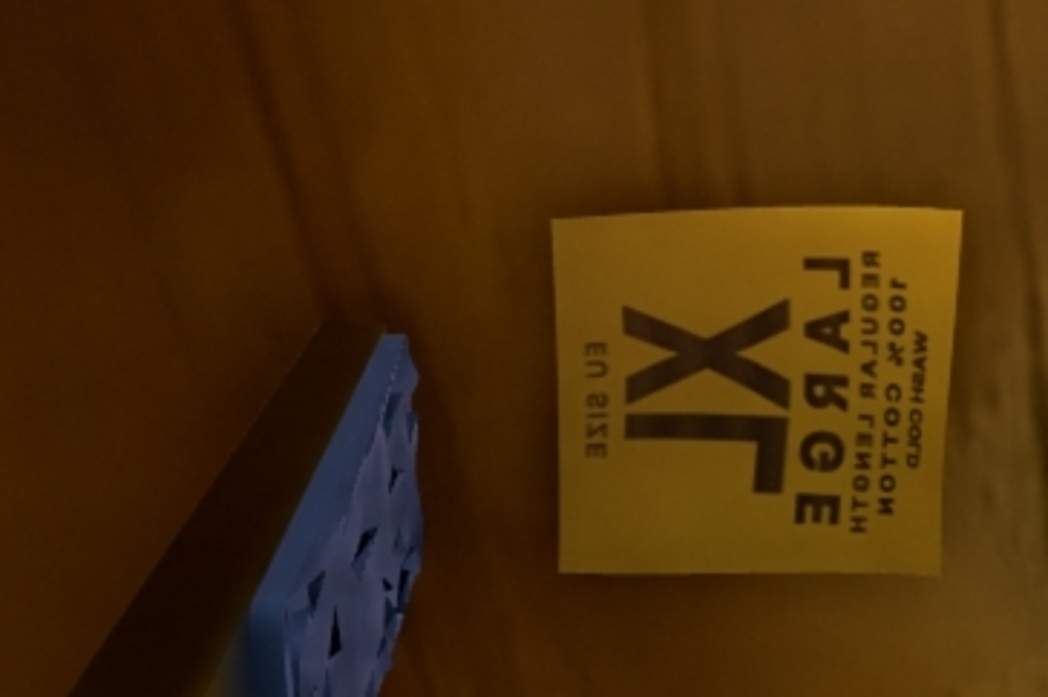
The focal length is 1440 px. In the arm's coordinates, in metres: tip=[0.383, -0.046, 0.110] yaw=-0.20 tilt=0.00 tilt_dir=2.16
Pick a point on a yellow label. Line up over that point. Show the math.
Yellow label: at (678, 381)
Going straight down, the gripper lands at: (747, 390)
Offset right in the picture ≈ -0.006 m
Offset up in the picture ≈ 0.001 m
Picture right, in the arm's axes = (cos(yaw), sin(yaw)) = (cos(-0.20), sin(-0.20)) = (0.980, -0.199)
Picture up, in the arm's axes = (-sin(yaw), cos(yaw)) = (0.199, 0.980)
Move = offset right * picture right + offset up * picture up = -0.006 * (0.980, -0.199) + 0.001 * (0.199, 0.980) = (-0.006, 0.002) m
New position = tip + move = (0.383, -0.046) + (-0.006, 0.002) = (0.377, -0.044) m
Distance to move = sqrt((-0.006)^2 + 0.002^2) = 0.006 m
Lined up before moving (within 0.02 m)? 0.006 < 0.02, so yes
